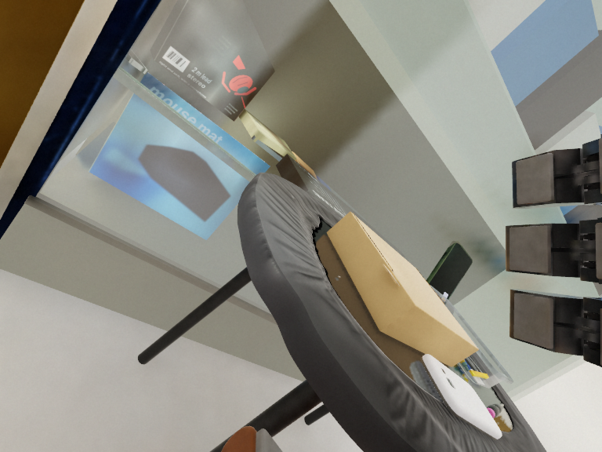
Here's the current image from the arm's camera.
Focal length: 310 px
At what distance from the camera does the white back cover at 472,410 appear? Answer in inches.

12.2 in

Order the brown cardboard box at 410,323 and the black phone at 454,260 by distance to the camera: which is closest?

the brown cardboard box

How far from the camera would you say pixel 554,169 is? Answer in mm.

163 mm

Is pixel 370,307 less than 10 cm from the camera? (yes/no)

no

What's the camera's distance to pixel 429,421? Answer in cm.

23.5 cm

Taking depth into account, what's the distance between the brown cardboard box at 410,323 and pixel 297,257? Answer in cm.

14.2 cm

